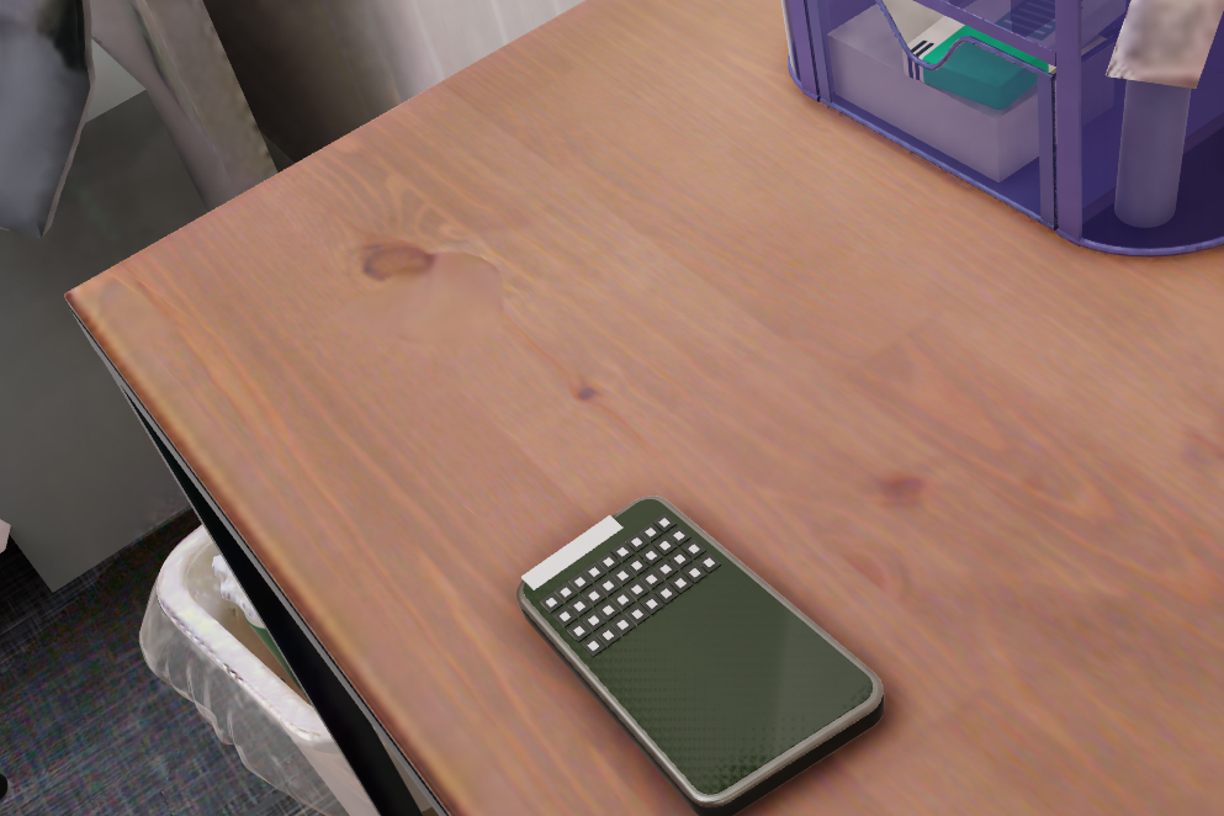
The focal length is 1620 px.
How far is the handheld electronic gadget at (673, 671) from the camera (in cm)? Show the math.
True size ≈ 5.9 cm
Edge pixels: (616, 722), (771, 586)
Size in pixels = √((771 − 616)² + (722 − 586)²) = 206 px
Depth = focal length × true size / size in pixels = 1620 × 5.9 / 206 = 46.4 cm
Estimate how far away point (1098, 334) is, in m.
0.51
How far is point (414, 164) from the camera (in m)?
0.65
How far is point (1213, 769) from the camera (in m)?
0.40
